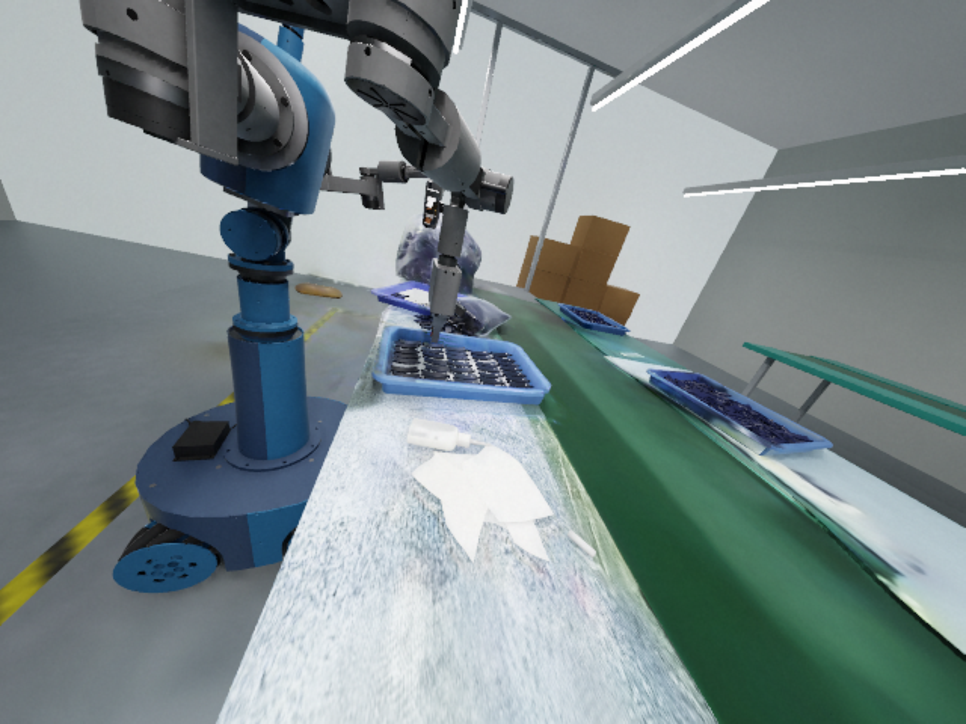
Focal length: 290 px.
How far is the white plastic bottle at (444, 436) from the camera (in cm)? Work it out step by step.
Actual span ≈ 12.3 cm
Opposite edges: (409, 430), (492, 445)
Span in the image = √((492 - 409)² + (445 - 430)²) = 84 px
Depth = focal length × actual span / span in the image = 290 × 12.3 / 84 = 42.5 cm
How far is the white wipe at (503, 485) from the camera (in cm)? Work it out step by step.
Actual span ≈ 11.0 cm
Opposite edges: (480, 451), (527, 520)
Span in the image = √((527 - 480)² + (520 - 451)²) = 83 px
Depth = focal length × actual span / span in the image = 290 × 11.0 / 83 = 38.4 cm
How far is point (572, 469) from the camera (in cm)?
43.7
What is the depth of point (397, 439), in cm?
40.8
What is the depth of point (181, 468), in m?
0.751
